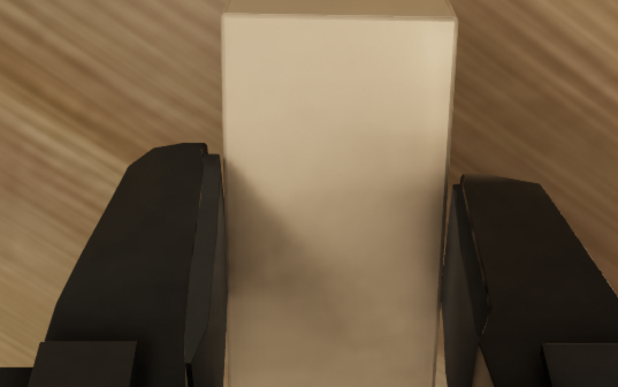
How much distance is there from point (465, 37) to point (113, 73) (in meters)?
0.070

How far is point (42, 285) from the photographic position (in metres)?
0.225

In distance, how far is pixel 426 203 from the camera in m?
0.136

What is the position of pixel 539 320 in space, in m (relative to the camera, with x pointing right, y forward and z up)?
(0.024, 0.109, -0.013)

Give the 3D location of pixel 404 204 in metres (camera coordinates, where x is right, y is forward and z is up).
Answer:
(0.013, 0.137, -0.001)

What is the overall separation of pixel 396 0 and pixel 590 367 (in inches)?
2.18

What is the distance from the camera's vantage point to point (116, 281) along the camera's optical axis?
0.373 feet

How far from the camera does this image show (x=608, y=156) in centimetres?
21.3

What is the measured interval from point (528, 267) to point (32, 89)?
0.411ft

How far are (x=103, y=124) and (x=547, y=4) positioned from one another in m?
0.092

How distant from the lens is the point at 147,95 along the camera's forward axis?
208 mm

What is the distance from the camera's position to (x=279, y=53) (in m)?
0.129

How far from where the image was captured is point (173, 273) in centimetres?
11.5

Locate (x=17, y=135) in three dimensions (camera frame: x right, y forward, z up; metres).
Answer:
(-0.060, 0.212, 0.012)

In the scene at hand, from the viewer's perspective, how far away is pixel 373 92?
0.131 meters

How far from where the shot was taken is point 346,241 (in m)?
0.139
